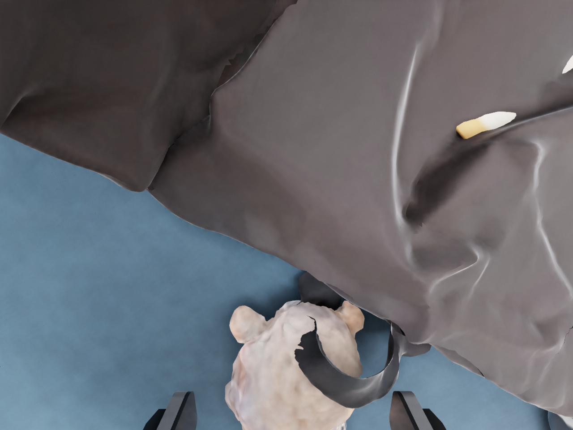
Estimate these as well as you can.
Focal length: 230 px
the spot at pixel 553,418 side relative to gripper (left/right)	right
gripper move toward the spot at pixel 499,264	91 millimeters to the right, then 58 millimeters up, then 11 millimeters forward
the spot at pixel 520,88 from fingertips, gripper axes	102 millimeters to the right, then 133 millimeters up, then 33 millimeters forward
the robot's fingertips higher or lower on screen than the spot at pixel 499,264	lower
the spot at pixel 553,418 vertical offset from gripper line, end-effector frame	54 millimeters down
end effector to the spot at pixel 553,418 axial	24 millimeters
